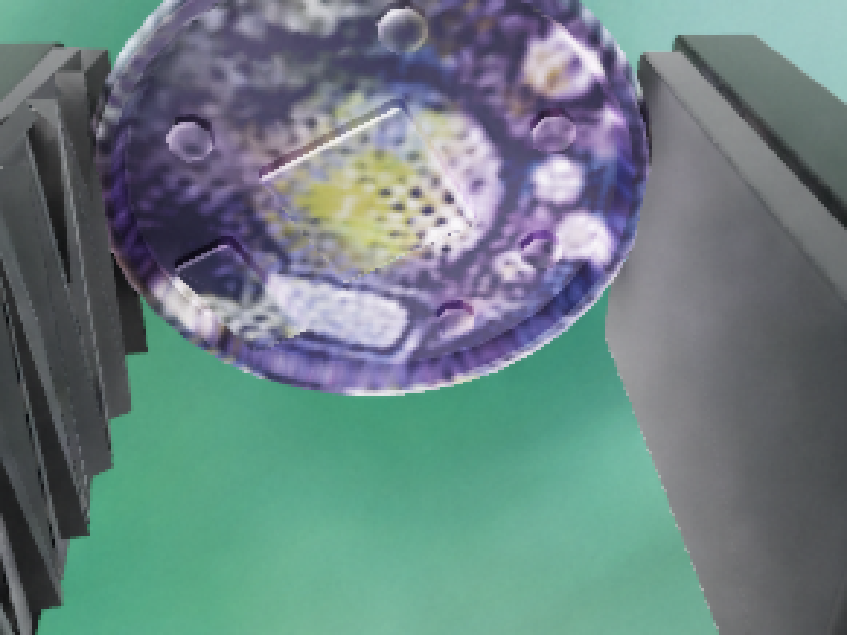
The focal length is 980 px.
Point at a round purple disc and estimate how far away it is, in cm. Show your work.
Location: (269, 199)
Opposite edges: (105, 204), (647, 107)
Span in pixels = √((647 - 105)² + (204 - 107)²) = 551 px
True span ≈ 4.2 cm
Distance = focal length × true span / span in pixels = 980 × 4.2 / 551 = 7.5 cm
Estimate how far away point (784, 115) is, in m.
0.06
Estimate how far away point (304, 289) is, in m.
0.09
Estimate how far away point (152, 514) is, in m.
0.21
